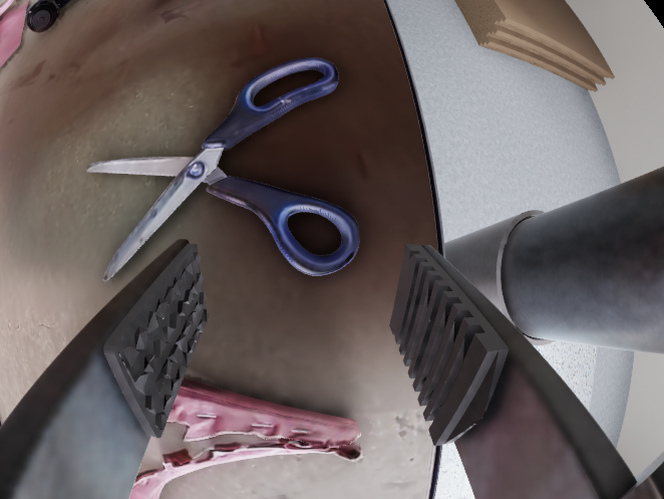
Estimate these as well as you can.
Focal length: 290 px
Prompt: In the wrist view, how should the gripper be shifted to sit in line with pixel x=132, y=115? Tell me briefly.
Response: 132 millimeters left and 62 millimeters up, roughly.

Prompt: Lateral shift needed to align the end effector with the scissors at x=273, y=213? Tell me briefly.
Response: Maybe 17 millimeters left.

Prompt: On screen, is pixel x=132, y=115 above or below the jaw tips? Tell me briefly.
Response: In the photo, pixel x=132, y=115 is above the jaw tips.

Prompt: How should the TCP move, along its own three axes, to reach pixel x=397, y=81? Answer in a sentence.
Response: Head 72 millimeters right, 80 millimeters up and 163 millimeters forward.

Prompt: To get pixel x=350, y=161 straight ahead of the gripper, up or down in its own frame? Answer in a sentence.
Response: In the gripper frame, pointing straight at pixel x=350, y=161 requires the gripper to move up.

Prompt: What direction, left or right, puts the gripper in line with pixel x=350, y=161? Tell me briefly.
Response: From what I can see, right.

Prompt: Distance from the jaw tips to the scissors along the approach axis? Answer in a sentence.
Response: The scissors are 96 millimeters ahead.

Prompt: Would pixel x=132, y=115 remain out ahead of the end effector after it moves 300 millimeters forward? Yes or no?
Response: No.

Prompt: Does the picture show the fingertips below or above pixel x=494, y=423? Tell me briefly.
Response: In the picture, the fingertips are above pixel x=494, y=423.

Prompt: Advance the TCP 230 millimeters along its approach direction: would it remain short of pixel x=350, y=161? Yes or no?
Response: No.

